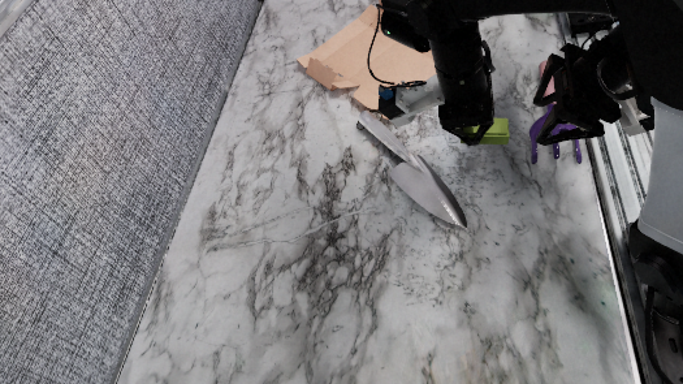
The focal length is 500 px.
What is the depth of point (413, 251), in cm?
75.4
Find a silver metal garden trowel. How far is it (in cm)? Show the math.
Position in the image: (420, 189)
Endpoints: (398, 185), (424, 160)
Apparent size = √((424 - 398)² + (185 - 160)²) = 36 px
Actual size ≈ 6.2 cm
Depth = focal length × actual size / apparent size = 500 × 6.2 / 36 = 86.1 cm
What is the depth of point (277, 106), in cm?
108.0
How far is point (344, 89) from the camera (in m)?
1.047
